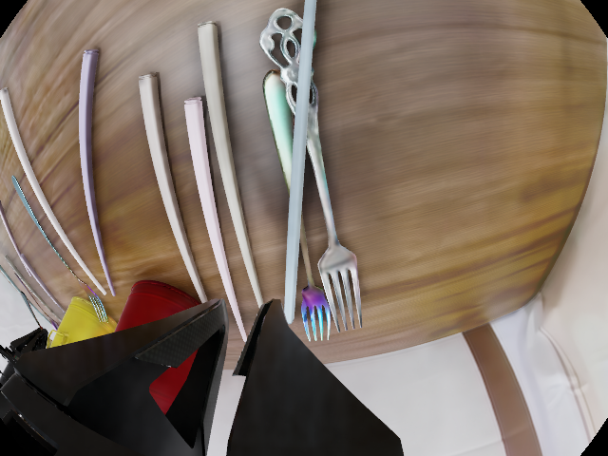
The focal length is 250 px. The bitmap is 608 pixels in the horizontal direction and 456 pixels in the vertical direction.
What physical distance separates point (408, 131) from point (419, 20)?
0.057 metres

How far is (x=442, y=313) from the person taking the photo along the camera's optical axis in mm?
219

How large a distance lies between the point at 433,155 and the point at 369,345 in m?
0.223

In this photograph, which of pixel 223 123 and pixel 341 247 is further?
pixel 341 247

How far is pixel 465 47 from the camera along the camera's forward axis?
0.258ft

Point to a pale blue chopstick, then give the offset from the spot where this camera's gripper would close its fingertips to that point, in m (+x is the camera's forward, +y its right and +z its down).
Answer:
(302, 118), offset (0.003, 0.021, -0.084)

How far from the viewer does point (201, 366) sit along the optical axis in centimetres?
7.4

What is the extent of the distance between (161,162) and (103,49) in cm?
7.8

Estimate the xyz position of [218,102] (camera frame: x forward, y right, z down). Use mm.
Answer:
(96, -39, -56)

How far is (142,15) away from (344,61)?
0.103 m

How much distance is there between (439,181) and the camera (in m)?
0.127

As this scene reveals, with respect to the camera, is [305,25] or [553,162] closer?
[305,25]

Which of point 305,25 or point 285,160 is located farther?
point 285,160

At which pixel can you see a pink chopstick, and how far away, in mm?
[198,142], 108 mm

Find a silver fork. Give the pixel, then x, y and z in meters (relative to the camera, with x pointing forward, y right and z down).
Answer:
(340,259), at (0.163, 0.025, 0.021)

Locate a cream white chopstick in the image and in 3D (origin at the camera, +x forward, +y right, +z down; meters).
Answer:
(29, 174), at (0.110, -0.230, -0.045)

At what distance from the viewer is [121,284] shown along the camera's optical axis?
19.8 centimetres

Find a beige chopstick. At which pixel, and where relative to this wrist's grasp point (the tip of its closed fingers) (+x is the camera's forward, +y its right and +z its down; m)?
(156, 141), offset (0.010, -0.054, -0.081)

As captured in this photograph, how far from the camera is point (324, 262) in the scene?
16.3 centimetres

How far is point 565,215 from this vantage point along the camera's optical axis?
5.39 inches

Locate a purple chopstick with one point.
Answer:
(91, 68)

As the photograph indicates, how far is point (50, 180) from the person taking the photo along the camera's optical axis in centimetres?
12.2

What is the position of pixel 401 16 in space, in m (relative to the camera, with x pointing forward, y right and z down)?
(0.075, 0.043, -0.094)
